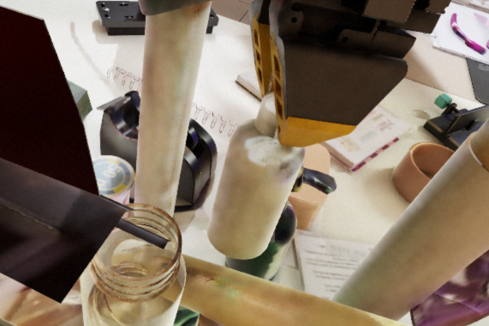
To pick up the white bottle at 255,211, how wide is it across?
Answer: Somewhere near 1.7 in.
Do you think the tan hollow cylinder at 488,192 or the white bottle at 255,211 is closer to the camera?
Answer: I'd say the tan hollow cylinder.
